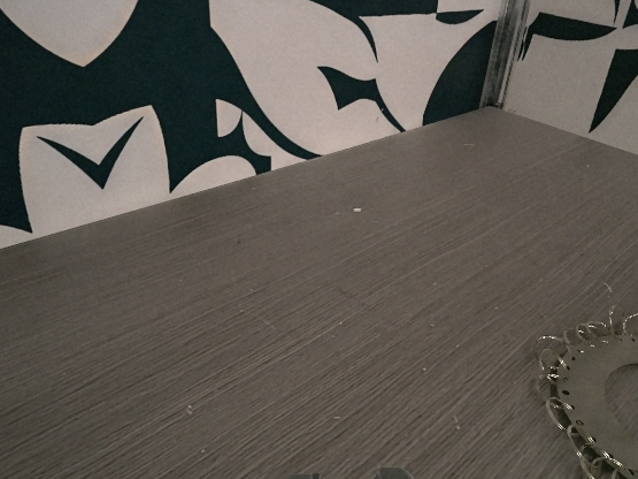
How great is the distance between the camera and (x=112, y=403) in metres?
0.309

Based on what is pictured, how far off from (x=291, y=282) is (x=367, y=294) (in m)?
0.054

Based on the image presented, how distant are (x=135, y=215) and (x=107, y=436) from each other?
9.27 inches

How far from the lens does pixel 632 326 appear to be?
0.398 meters

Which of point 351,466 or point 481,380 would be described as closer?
point 351,466

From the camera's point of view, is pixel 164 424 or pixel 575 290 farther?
pixel 575 290

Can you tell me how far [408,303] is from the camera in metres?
0.404

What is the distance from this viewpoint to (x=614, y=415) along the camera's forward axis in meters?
0.323

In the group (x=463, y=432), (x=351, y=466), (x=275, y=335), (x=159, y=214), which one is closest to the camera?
(x=351, y=466)

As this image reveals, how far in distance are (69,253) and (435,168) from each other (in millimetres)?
363

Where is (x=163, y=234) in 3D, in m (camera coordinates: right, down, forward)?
(-0.119, -0.004, 0.465)

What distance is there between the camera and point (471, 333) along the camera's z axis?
0.379 metres

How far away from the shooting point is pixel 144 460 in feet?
0.916

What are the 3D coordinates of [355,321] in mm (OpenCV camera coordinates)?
(24, 53, 382)

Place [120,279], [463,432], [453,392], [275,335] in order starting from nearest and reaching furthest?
[463,432], [453,392], [275,335], [120,279]

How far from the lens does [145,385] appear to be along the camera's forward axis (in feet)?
1.055

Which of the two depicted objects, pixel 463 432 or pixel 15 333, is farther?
pixel 15 333

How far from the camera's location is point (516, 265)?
1.505 ft

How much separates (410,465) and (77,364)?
0.617 ft

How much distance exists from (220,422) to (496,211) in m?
0.341

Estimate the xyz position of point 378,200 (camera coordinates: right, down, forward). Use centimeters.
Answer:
(5.5, -3.5, 54.2)

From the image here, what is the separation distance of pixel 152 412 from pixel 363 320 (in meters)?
0.143

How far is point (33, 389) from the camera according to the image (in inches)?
12.35
